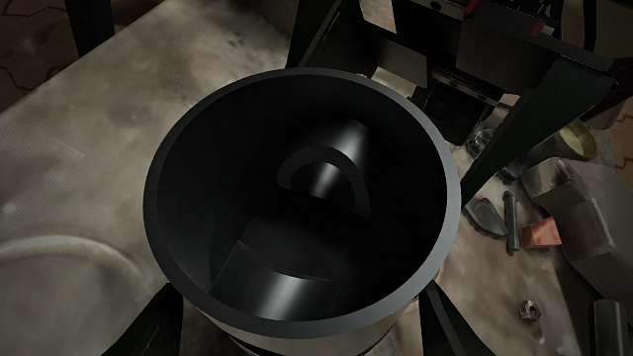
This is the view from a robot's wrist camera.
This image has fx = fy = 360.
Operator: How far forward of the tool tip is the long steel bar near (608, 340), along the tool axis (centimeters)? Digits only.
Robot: 11.2
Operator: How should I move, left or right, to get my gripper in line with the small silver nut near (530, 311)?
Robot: right
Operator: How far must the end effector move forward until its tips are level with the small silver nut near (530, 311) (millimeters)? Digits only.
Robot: 123
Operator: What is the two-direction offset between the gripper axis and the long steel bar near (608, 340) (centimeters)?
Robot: right: 24.2 / down: 13.8
